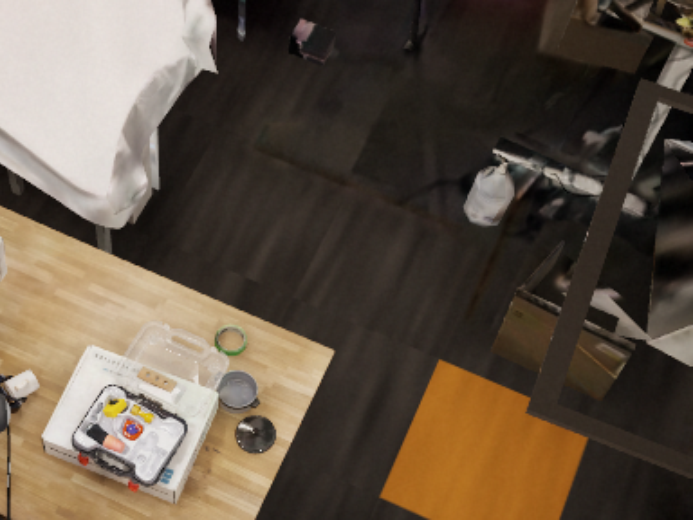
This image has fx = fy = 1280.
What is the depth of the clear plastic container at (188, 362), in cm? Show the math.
Real size ≈ 50.0 cm
Edge pixels: (107, 471), (193, 334)
Size in pixels = √((193 - 107)² + (471 - 334)²) = 162 px
Depth = focal length · real size / size in pixels = 1280 · 50.0 / 162 = 395.1 cm
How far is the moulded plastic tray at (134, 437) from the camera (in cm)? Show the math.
Real size ≈ 26.9 cm
Edge pixels: (88, 412), (169, 457)
Size in pixels = √((169 - 88)² + (457 - 412)²) = 93 px
Depth = focal length · real size / size in pixels = 1280 · 26.9 / 93 = 370.2 cm
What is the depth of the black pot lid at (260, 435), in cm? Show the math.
Real size ≈ 12.4 cm
Edge pixels: (234, 435), (276, 435)
Size in pixels = 276 - 234 = 42 px
Depth = focal length · real size / size in pixels = 1280 · 12.4 / 42 = 377.9 cm
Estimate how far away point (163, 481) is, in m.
3.635
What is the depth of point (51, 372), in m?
3.922
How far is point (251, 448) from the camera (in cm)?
380.4
